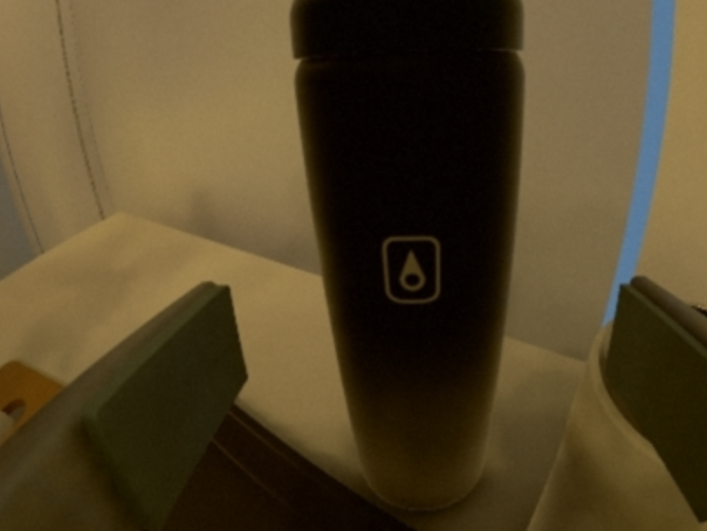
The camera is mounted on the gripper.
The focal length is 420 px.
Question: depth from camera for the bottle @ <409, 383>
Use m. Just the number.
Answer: 0.143

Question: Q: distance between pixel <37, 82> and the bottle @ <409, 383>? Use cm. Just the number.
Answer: 152.7

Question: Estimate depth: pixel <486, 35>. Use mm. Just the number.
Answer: 91

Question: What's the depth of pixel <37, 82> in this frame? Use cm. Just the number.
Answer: 102.0

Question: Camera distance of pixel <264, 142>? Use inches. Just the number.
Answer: 20.3

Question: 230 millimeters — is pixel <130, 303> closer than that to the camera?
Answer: no

